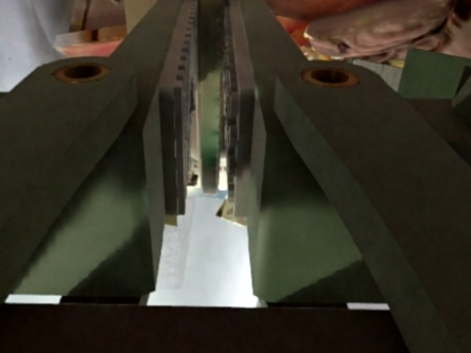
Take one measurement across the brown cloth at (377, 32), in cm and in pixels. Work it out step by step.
Real span ≈ 15.6 cm
Opposite edges: (312, 49), (449, 14)
Apparent span = √((449 - 312)² + (49 - 14)²) = 141 px
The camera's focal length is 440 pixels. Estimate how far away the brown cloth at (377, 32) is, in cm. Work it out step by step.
Distance = focal length × real span / apparent span = 440 × 15.6 / 141 = 48.7 cm
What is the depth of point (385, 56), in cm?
51.0
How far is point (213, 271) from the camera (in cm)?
130.3
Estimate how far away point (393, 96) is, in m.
0.04
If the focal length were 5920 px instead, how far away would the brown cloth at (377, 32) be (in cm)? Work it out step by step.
Distance = focal length × real span / apparent span = 5920 × 15.6 / 141 = 655.0 cm
